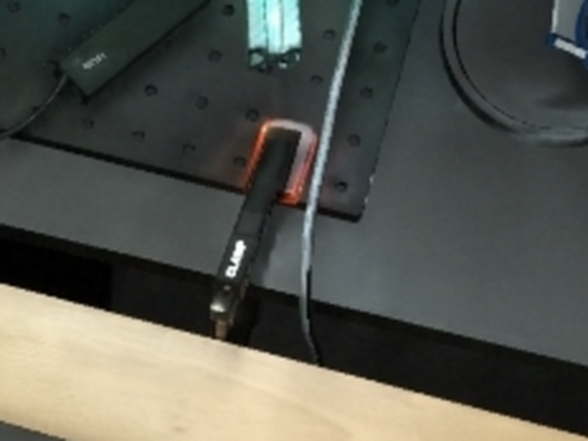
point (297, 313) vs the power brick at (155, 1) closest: The power brick at (155, 1)
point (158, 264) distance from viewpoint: 11.3 feet
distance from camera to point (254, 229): 11.2 feet
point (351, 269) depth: 11.3 feet
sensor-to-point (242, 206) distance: 11.2 feet
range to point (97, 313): 11.3 feet
